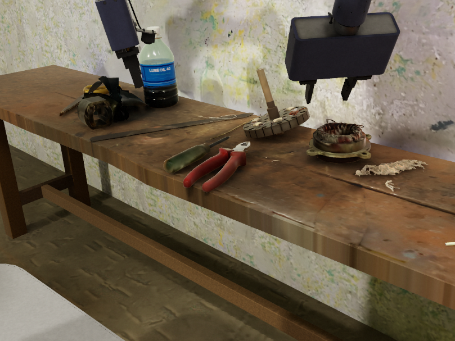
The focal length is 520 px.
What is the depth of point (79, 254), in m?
1.510
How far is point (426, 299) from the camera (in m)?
1.067
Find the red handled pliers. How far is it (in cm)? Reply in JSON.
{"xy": [229, 156], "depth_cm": 87.6}
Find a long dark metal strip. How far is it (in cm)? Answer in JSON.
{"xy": [195, 122], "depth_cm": 109.8}
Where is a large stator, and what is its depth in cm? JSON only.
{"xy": [328, 137], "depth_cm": 87.4}
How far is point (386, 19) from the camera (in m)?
0.738
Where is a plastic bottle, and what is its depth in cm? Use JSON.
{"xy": [161, 82], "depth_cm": 118.7}
